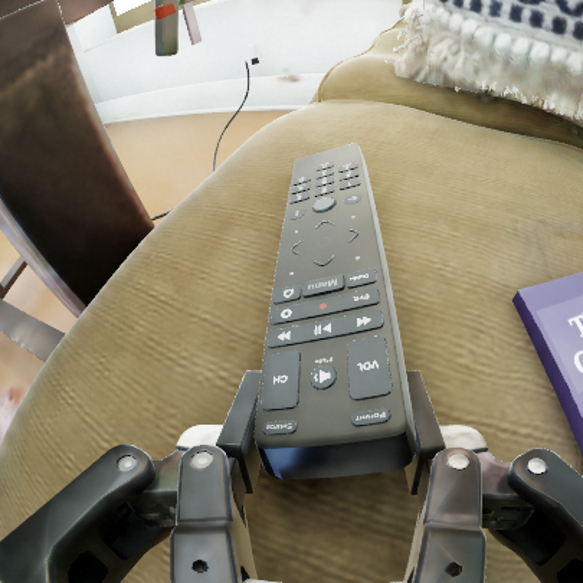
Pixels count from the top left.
The estimated width of the dark grey remote is 0.043m.
